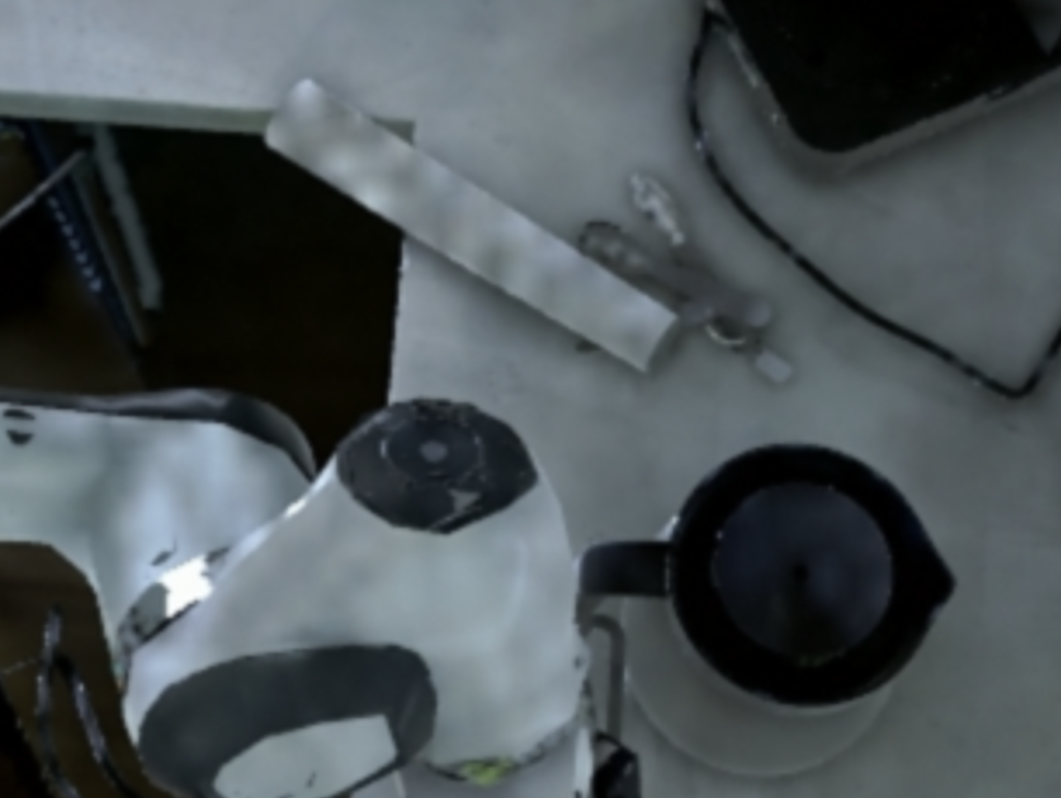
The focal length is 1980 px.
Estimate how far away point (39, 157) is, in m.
1.379
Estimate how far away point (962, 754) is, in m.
1.121
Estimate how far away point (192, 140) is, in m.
1.347
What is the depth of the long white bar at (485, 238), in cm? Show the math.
Real size ≈ 28.7 cm
Edge pixels: (277, 106), (665, 352)
Apparent size = sqrt((665 - 277)^2 + (352 - 106)^2) = 459 px
Depth = focal length * real size / apparent size = 1980 * 28.7 / 459 = 123.8 cm
